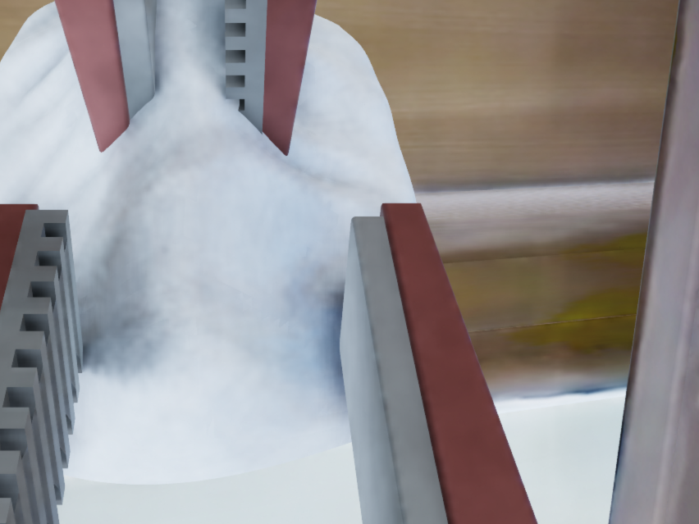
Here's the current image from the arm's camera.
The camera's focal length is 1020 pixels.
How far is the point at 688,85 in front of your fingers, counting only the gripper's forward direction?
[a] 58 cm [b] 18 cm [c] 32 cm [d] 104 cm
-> b
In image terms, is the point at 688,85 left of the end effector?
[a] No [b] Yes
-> a
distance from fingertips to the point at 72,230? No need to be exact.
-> 2 cm.
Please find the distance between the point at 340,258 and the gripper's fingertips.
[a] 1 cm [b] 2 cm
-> b
